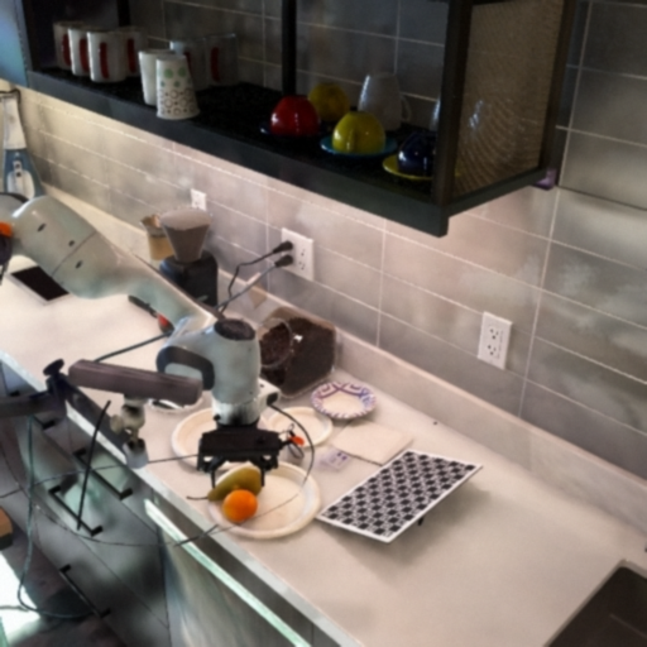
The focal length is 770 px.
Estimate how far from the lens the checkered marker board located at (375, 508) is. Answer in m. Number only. 1.48
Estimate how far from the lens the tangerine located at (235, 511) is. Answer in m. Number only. 1.46
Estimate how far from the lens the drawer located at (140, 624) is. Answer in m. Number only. 2.01
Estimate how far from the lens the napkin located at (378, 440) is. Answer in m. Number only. 1.72
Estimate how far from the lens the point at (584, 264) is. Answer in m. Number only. 1.40
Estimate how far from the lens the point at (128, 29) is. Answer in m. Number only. 1.90
